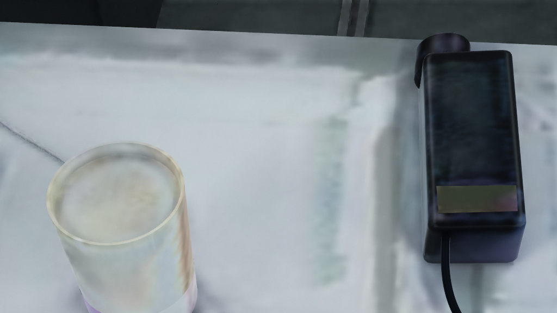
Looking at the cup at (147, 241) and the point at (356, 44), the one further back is the point at (356, 44).
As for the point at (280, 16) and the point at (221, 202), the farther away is the point at (280, 16).
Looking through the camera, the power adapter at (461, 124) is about 746 millimetres away.
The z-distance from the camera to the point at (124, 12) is 1624 millimetres.
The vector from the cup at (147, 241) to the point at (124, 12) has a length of 990 millimetres.
